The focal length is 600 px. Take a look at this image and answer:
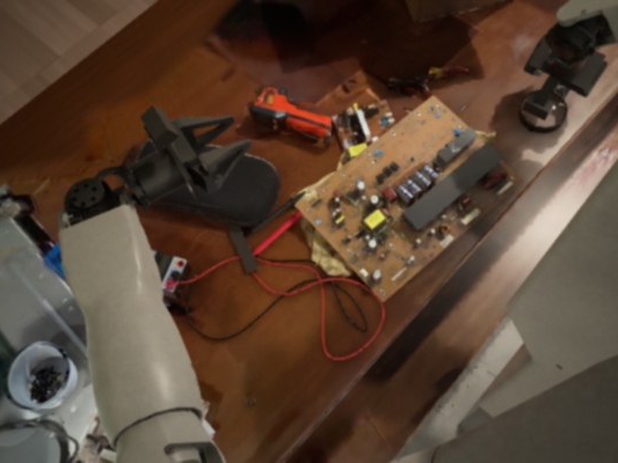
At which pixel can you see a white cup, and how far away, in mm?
(38,355), 931 mm

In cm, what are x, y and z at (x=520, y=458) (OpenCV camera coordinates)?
(12.1, 13.1, 34.5)

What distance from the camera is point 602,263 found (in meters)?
0.479

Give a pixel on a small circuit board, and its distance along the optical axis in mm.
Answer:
(360, 131), 1099 mm

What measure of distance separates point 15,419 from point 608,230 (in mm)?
864

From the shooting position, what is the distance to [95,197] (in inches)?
29.44

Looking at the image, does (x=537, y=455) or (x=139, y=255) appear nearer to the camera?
(x=537, y=455)

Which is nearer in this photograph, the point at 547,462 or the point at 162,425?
the point at 547,462

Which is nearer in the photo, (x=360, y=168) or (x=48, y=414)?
(x=48, y=414)

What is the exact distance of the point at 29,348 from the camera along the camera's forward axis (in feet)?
2.974

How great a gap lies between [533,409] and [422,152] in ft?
2.427

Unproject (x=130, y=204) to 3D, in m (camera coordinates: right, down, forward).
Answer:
(-0.229, -0.035, 0.765)

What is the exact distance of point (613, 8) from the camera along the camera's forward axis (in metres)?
0.820

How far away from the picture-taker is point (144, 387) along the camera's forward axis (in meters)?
0.587

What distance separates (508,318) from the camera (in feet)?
5.011

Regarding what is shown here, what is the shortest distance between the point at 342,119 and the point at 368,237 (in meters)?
0.247

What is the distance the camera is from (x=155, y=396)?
585 millimetres

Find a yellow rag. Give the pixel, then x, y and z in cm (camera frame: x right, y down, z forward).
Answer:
(334, 259), at (4.2, 4.7, 100.0)

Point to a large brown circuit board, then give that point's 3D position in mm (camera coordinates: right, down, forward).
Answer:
(471, 177), at (276, -92, 1021)

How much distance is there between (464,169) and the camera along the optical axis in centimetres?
102.5

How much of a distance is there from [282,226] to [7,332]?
0.483 m
